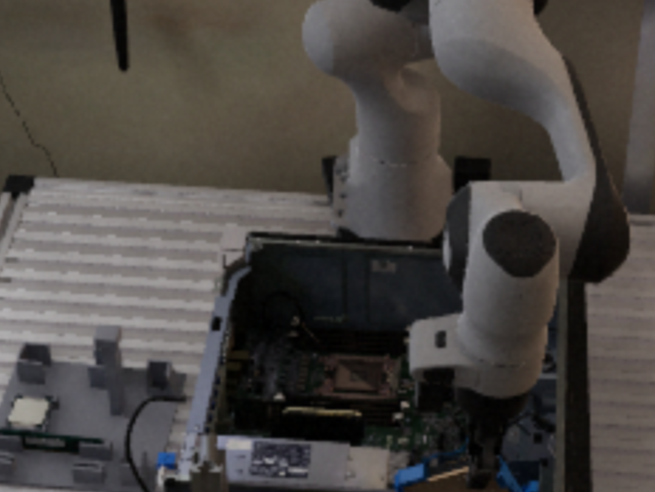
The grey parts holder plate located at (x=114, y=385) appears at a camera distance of 2.4 m.
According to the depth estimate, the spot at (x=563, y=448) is 2.2 m from the camera.
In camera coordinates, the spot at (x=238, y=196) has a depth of 2.8 m.
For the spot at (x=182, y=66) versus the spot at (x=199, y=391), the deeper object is the spot at (x=182, y=66).
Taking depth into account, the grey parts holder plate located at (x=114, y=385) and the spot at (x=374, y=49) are 0.5 m apart.
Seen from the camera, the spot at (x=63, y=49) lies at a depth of 2.9 m.
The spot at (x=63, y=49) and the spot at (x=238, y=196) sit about 0.4 m from each other.
